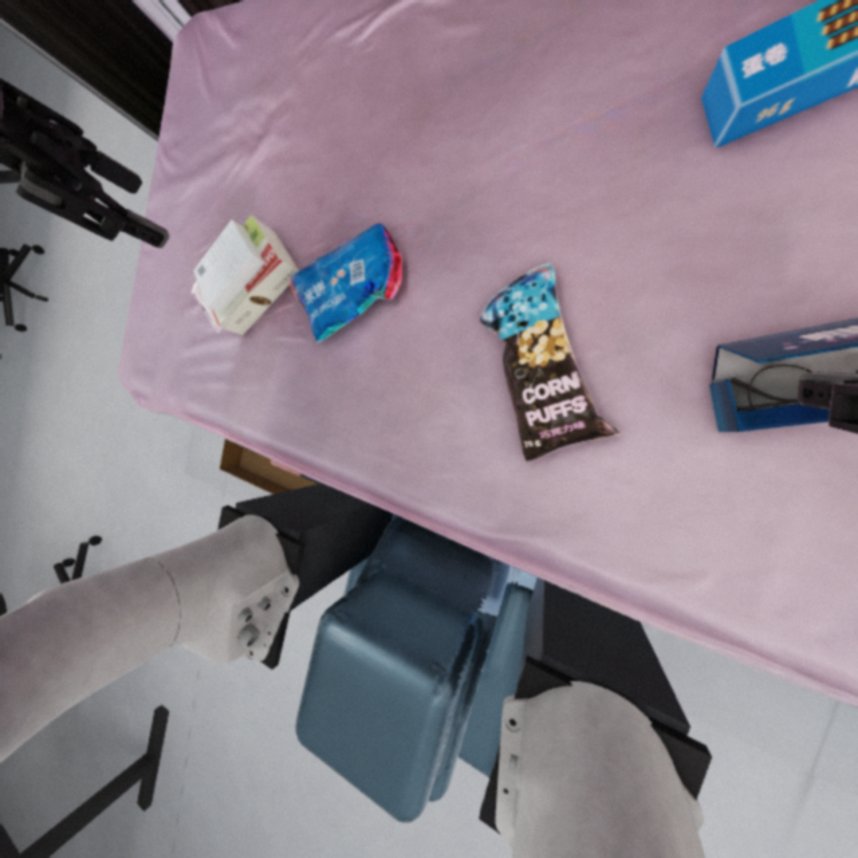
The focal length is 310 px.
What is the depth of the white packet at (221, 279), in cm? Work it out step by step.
True size ≈ 14.2 cm
Edges: (202, 308), (254, 231)
Size in the image = sqrt((254 - 202)^2 + (308 - 231)^2) = 93 px
Depth = focal length * true size / size in the image = 310 * 14.2 / 93 = 47.3 cm
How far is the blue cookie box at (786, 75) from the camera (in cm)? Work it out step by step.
True size ≈ 7.5 cm
Edges: (765, 26), (802, 111)
Size in the image = sqrt((802 - 765)^2 + (111 - 26)^2) = 93 px
Depth = focal length * true size / size in the image = 310 * 7.5 / 93 = 25.0 cm
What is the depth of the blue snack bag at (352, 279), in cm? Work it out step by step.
True size ≈ 15.6 cm
Edges: (303, 309), (399, 251)
Size in the image = sqrt((399 - 303)^2 + (309 - 251)^2) = 112 px
Depth = focal length * true size / size in the image = 310 * 15.6 / 112 = 43.2 cm
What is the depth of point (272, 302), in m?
0.496
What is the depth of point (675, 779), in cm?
28.4
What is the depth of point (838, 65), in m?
0.242
